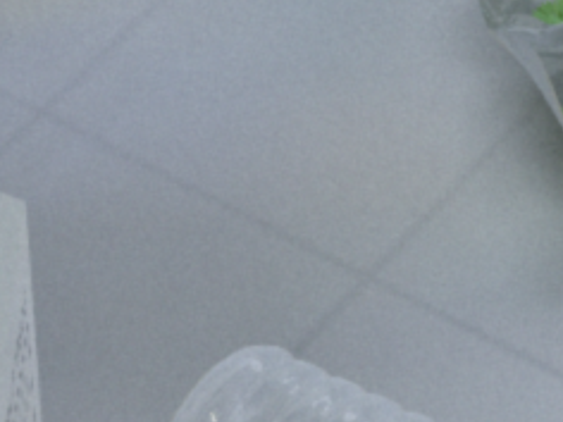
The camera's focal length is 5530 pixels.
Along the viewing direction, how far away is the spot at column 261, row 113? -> 1.53 m
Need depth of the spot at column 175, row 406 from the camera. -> 1.45 m
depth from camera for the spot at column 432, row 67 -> 1.54 m
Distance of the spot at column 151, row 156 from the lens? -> 1.51 m
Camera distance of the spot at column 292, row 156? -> 1.51 m
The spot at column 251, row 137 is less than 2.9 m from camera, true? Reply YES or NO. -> YES
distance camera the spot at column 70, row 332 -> 1.47 m
